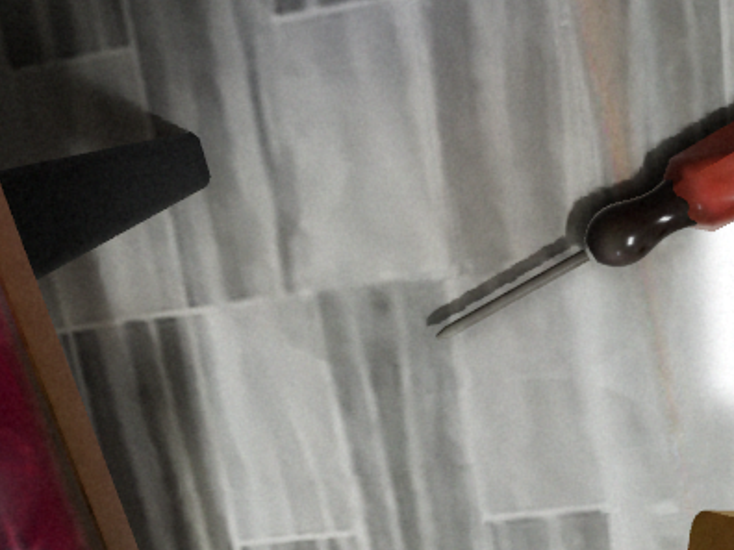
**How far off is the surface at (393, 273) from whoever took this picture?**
The surface at (393, 273) sits about 455 millimetres away.

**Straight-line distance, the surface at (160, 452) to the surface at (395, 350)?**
They're about 141 millimetres apart.

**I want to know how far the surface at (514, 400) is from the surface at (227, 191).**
Close to 180 millimetres.

